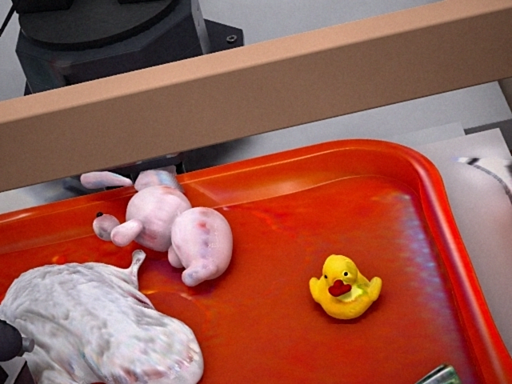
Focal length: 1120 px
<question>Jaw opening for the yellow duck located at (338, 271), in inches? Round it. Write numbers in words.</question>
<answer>one inch</answer>
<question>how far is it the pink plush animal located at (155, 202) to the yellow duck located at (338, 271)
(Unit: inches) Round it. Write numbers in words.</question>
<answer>five inches</answer>
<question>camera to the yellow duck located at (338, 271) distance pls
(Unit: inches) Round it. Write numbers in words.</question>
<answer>twenty-one inches</answer>
